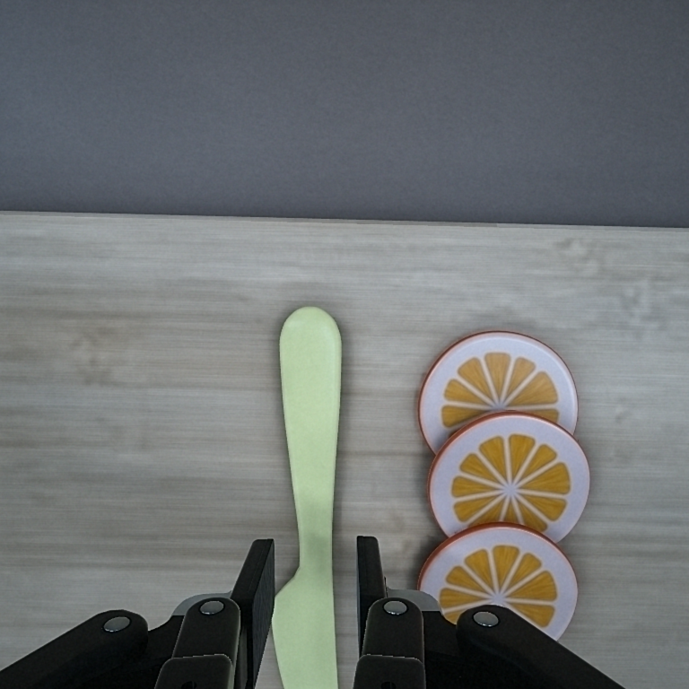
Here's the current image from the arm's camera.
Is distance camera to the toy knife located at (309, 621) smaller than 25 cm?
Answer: yes
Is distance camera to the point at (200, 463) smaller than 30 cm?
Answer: yes
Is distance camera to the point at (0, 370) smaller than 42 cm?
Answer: yes
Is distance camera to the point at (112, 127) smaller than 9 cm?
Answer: no
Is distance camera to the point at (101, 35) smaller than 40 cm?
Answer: yes
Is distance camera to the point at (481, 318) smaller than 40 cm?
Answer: yes
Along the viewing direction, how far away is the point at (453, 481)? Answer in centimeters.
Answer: 18.1
